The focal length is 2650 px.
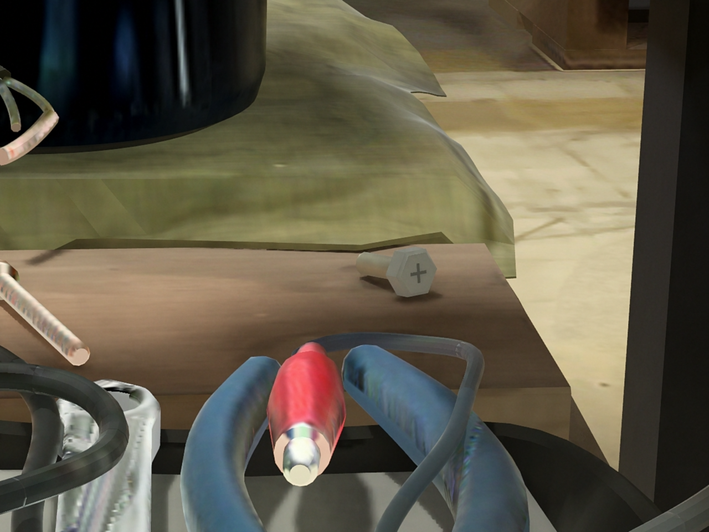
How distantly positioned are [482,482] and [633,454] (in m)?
0.729

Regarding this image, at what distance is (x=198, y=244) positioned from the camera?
0.587 m

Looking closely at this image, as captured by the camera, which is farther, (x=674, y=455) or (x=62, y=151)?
(x=674, y=455)

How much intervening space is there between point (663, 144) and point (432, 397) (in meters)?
0.651

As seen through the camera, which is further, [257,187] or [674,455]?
[674,455]

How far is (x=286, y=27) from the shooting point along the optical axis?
2.593ft

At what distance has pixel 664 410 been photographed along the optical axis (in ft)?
3.488

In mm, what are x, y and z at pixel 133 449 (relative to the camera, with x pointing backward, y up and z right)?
(-407, -28, -34)

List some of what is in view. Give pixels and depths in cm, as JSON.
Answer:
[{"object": "cable", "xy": [308, 422], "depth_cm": 39.1}, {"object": "long screw", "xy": [25, 299], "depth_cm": 53.1}, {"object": "short bolt", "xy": [405, 280], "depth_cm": 55.3}]

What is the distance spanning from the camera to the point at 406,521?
41.2cm

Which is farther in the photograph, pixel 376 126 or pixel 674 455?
pixel 674 455

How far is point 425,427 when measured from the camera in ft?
1.342

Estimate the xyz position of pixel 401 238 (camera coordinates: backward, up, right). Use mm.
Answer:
(-592, 6, 10)

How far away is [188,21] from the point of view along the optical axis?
2.113 feet

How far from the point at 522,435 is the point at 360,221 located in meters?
0.205

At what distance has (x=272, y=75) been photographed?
73.0 cm

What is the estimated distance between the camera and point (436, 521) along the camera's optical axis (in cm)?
41.3

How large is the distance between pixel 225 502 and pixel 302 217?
25.5 cm
